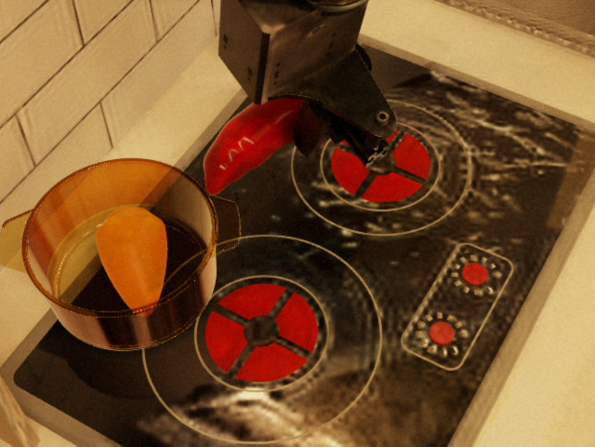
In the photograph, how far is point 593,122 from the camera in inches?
19.61

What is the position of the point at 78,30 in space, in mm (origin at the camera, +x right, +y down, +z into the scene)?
(-100, -88, 432)

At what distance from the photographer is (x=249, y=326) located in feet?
1.41

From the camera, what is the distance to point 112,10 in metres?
0.45

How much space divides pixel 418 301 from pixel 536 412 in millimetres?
72

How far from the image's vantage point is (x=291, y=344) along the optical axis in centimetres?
42.3

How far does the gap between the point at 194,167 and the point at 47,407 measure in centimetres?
14.4

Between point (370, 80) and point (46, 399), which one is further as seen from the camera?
point (46, 399)

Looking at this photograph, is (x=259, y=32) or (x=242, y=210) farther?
(x=242, y=210)

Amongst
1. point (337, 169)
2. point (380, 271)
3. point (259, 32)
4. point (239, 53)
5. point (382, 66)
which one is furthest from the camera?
point (382, 66)

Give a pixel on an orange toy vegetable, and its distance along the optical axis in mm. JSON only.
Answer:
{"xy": [140, 239], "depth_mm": 420}

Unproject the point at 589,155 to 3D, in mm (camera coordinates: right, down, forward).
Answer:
(150, -35, 484)

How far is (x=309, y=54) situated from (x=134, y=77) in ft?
0.57

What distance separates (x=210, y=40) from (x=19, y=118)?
156mm

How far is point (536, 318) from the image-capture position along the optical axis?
43.0cm

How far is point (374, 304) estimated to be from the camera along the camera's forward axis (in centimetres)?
43.4

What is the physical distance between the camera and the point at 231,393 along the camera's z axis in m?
0.41

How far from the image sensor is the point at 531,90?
51.7 cm
